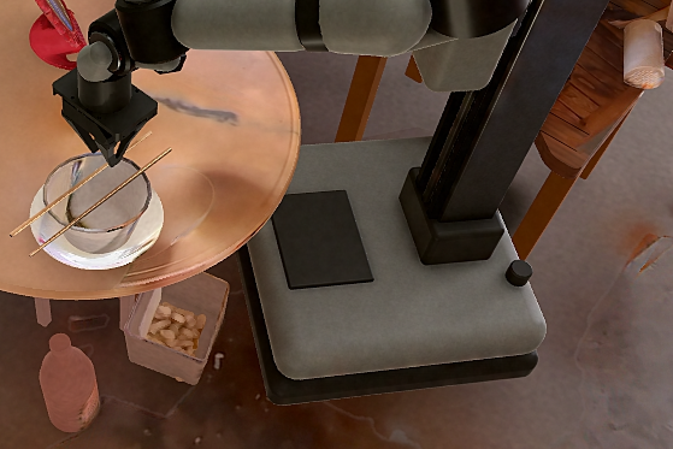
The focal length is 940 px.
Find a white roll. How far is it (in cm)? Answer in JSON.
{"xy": [638, 46], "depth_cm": 158.2}
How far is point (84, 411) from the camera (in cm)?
158.0
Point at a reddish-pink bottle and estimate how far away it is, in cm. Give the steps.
Location: (80, 394)
Opposite edges: (42, 388), (94, 375)
Size in pixels = sqrt((94 - 42)^2 + (388 - 375)^2) = 54 px
Actual size: about 8.7 cm
Distance from the camera = focal length * actual size / size in pixels = 940 * 8.7 / 54 = 151.4 cm
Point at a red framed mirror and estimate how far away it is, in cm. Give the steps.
Location: (48, 40)
Opposite edges: (30, 28), (84, 38)
Size in pixels = sqrt((84 - 30)^2 + (38 - 28)^2) = 55 px
Actual size: about 8.5 cm
Distance from the camera = focal length * actual size / size in pixels = 940 * 8.5 / 55 = 145.3 cm
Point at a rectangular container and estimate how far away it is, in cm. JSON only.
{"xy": [205, 300], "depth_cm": 175.5}
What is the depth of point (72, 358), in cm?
148.9
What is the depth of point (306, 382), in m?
1.582
